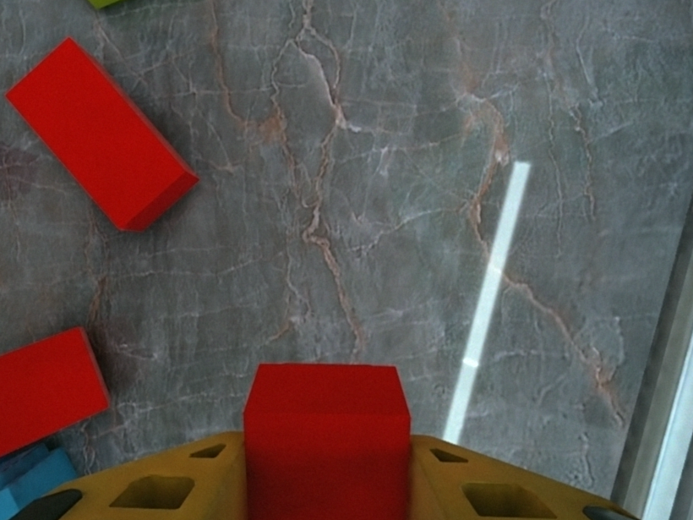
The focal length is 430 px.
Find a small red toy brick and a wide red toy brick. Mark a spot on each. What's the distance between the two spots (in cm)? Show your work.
Small red toy brick: pixel (324, 495), depth ≈ 8.5 cm
Wide red toy brick: pixel (74, 119), depth ≈ 15.3 cm
Difference in the image plane ≈ 12.8 cm
Depth difference = 15.3 - 8.5 = 6.8 cm
Distance = sqrt(difference in the image plane^2 + depth difference^2) = sqrt(12.8^2 + 6.8^2) = 14.5 cm
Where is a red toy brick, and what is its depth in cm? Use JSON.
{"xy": [16, 402], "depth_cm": 14.7}
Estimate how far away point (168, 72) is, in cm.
17.6
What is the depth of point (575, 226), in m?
0.171
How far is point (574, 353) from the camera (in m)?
0.171
